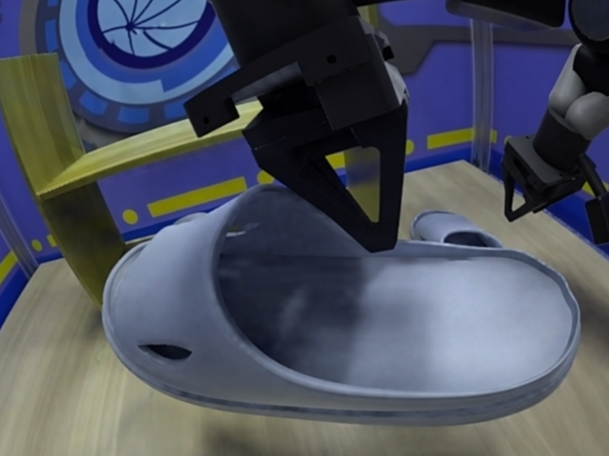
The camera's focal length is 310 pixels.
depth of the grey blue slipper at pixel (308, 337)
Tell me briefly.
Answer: 131 mm or so.
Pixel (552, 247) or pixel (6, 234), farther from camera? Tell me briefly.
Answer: Looks like pixel (6, 234).
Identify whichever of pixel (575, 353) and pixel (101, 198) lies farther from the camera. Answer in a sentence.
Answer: The farther one is pixel (101, 198).
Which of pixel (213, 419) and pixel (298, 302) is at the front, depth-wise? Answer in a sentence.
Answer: The nearer one is pixel (298, 302).
